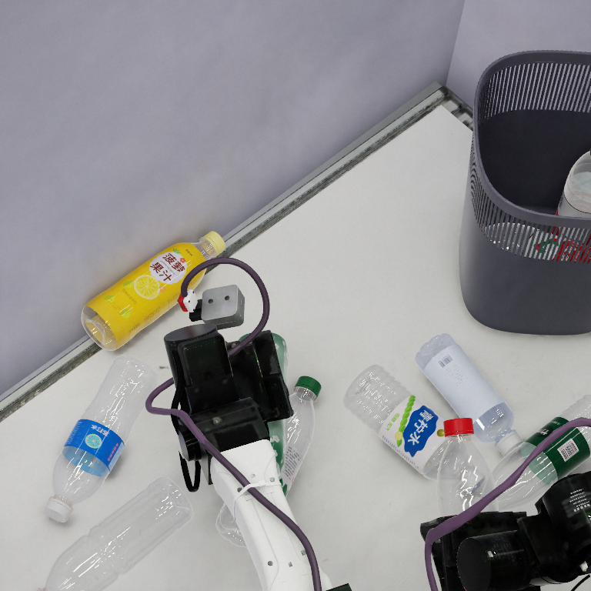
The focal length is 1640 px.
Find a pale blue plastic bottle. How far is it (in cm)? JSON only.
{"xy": [445, 371], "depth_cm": 203.0}
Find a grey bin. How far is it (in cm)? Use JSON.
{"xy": [504, 158], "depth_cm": 213.9}
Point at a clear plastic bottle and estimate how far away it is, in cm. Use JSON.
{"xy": [110, 415], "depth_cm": 196.3}
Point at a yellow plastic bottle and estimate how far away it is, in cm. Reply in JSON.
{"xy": [148, 298], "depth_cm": 205.1}
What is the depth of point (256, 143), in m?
2.08
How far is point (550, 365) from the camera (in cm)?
210.3
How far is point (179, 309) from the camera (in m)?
2.12
